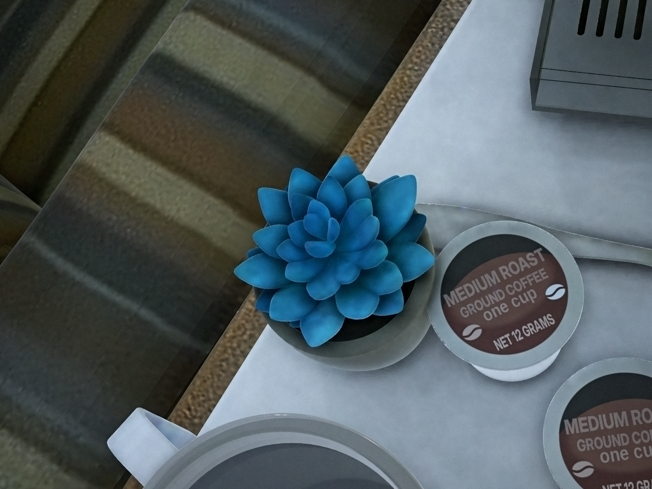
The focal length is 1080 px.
Width across the coffee pod near (489, 280), please. Answer: 4.9 cm
Is the blue plant near (328, 277) small enough across to fit a 15 cm opening? Answer: yes
What distance is there between the blue plant near (328, 277) and the coffee pod near (489, 280)? Answer: 5.4 cm
